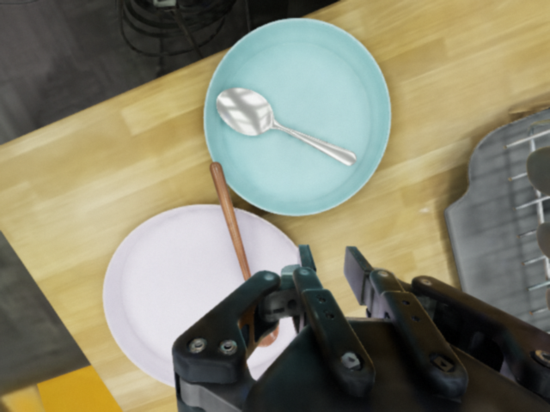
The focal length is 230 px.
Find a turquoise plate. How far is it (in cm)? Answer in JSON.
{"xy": [274, 166], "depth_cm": 25.9}
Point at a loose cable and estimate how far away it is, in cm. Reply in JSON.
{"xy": [117, 7], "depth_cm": 23.8}
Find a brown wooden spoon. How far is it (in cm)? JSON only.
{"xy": [228, 204], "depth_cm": 23.7}
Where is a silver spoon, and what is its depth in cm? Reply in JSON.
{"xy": [257, 111], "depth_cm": 24.6}
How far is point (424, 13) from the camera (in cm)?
23.4
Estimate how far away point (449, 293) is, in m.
0.10
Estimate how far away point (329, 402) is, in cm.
6.0
